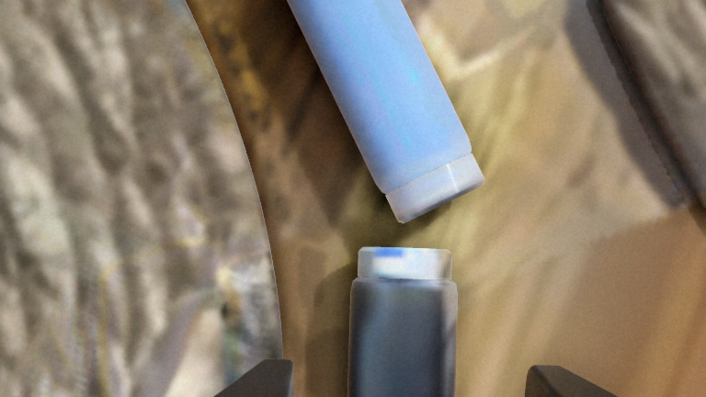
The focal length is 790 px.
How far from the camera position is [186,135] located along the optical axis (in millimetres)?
131

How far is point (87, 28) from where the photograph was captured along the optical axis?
0.13m

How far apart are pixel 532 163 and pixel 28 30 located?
0.09 meters

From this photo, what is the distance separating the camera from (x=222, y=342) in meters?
0.13

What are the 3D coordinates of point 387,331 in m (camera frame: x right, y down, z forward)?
(0.005, 0.020, 0.118)

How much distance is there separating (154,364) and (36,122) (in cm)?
4.4

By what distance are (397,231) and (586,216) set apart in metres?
0.03

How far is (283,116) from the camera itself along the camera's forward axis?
138 mm

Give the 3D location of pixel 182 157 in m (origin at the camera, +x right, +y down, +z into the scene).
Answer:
(-0.028, -0.007, 0.130)

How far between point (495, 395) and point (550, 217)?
0.03 meters

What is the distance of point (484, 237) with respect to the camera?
0.449 feet

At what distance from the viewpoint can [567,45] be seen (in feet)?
0.46

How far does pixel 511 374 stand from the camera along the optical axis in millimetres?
135

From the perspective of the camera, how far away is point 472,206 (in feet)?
0.45
